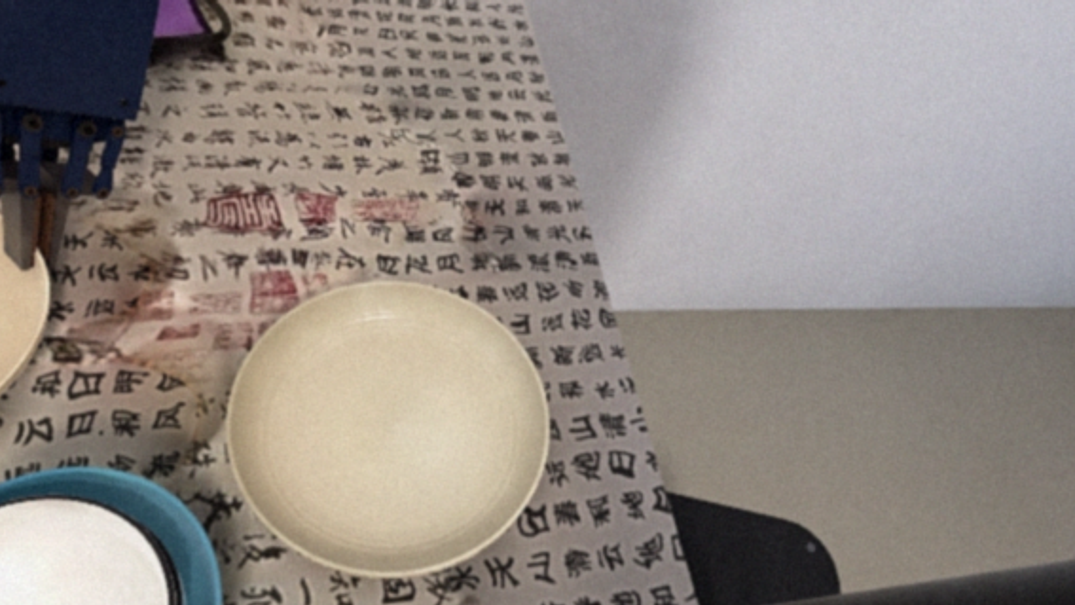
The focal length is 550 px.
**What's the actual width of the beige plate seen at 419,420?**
About 19.5 centimeters

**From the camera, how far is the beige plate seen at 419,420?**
About 36.2 centimeters

